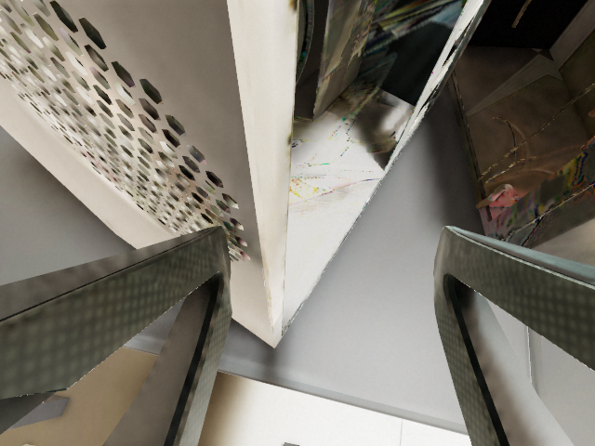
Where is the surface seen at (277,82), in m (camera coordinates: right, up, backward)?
(-0.002, 0.017, -0.036)

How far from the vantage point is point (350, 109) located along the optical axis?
37.1 cm

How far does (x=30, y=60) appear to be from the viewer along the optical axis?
2.63 inches

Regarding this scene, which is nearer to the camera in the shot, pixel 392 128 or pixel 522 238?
pixel 522 238

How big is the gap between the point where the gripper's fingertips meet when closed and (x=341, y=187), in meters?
0.246

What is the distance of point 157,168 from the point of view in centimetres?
7.2

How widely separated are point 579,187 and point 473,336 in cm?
22.4

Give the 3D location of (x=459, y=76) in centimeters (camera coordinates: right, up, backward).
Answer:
(22.2, 20.0, -39.1)

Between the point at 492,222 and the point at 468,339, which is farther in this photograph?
the point at 492,222

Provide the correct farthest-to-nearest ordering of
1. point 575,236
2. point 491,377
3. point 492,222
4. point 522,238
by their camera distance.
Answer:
point 492,222, point 522,238, point 575,236, point 491,377

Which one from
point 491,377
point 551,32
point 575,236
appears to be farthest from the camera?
point 551,32

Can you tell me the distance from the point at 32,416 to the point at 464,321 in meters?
1.005

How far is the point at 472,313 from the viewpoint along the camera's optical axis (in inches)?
2.37

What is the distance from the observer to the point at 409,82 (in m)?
0.365

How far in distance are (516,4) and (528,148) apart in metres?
0.193

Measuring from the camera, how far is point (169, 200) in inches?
3.36

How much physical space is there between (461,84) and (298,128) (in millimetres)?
235

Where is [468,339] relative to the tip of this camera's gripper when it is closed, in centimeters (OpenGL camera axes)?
(2.7, -1.7, 1.6)

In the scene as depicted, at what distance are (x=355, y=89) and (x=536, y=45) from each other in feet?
0.933

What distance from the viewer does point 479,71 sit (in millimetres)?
395

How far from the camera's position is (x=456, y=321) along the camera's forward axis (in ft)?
0.196

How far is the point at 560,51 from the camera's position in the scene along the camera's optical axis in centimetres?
39.2

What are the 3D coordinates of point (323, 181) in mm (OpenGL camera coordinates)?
(29, 44, -315)

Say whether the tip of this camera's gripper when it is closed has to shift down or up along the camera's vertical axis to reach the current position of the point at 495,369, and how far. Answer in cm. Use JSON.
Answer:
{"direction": "down", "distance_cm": 2.1}

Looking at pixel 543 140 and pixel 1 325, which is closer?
pixel 1 325

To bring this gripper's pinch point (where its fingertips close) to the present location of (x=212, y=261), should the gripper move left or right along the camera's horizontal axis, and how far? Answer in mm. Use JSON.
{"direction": "left", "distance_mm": 26}

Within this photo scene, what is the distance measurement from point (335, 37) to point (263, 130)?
0.990 ft
